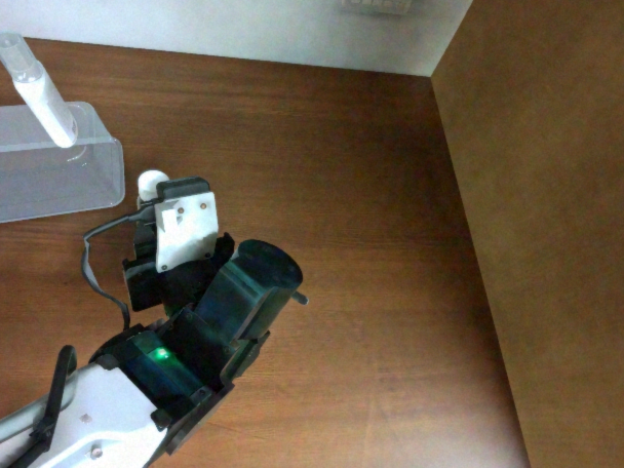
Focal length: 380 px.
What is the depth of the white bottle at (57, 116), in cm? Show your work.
Physical size ≈ 9.2 cm
Opposite edges: (33, 82), (75, 141)
Size in pixels = sqrt((75 - 33)^2 + (141 - 82)^2) = 72 px
Distance = focal length * physical size / size in pixels = 380 * 9.2 / 72 = 48.6 cm
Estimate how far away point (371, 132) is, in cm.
73.5
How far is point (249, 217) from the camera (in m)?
0.609
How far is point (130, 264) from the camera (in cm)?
33.4
